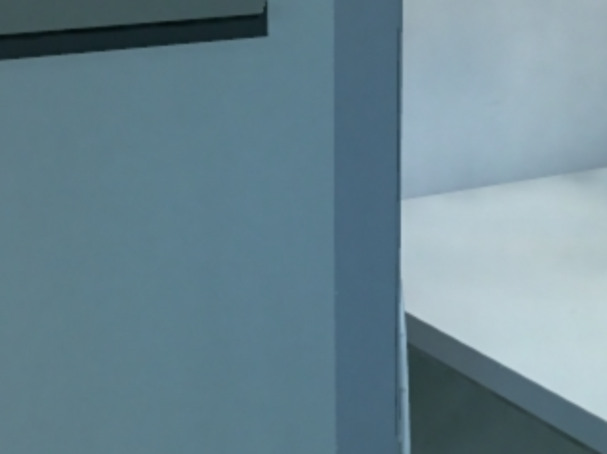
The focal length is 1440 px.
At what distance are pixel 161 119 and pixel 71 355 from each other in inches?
4.92

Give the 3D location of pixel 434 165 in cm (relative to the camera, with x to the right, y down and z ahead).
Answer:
(13.2, -6.2, 144.4)

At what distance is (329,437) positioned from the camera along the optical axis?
2.637ft

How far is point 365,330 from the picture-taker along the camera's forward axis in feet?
2.620

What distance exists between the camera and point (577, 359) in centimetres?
101.6

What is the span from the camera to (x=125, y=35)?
2.251 feet

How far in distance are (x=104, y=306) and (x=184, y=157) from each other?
0.084 metres

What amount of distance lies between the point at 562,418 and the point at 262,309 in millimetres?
287

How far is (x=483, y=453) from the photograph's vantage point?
1572 millimetres

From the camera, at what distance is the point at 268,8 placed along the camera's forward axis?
0.722 m

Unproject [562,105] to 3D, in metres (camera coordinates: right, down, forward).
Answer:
(0.272, -0.127, 1.506)

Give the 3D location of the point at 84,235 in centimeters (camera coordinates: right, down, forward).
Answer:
(-10.6, 0.4, 70.2)

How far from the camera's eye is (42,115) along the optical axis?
677 mm

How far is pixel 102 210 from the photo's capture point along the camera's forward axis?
70.3 cm

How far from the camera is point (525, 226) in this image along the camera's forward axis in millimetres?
1342
